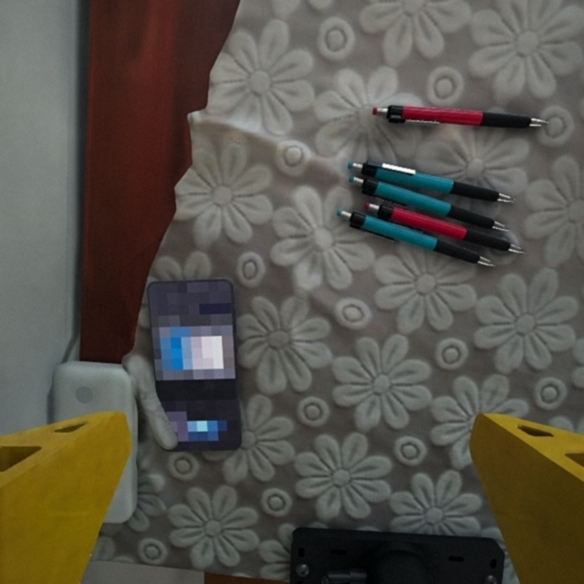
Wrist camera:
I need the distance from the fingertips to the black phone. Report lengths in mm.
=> 225
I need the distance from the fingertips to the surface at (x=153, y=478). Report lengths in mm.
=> 298
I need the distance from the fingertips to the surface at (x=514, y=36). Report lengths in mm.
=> 348
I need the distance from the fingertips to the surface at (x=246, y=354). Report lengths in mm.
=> 219
